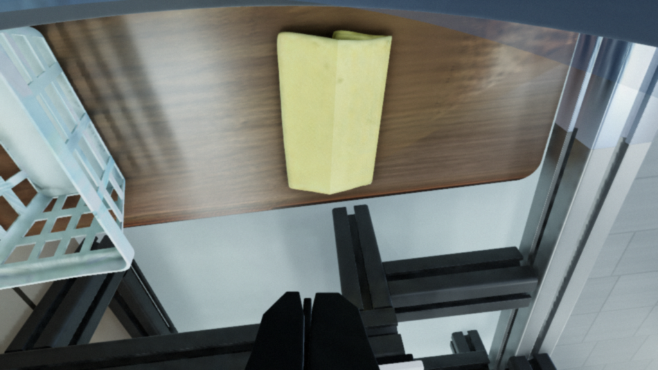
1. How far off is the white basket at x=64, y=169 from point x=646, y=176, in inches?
73.2 inches.
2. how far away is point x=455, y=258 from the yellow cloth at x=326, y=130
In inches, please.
7.0 inches.
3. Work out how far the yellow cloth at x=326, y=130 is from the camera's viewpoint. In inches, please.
8.8 inches.
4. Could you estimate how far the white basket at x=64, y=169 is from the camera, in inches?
6.7 inches.
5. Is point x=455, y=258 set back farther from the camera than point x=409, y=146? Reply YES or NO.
YES.
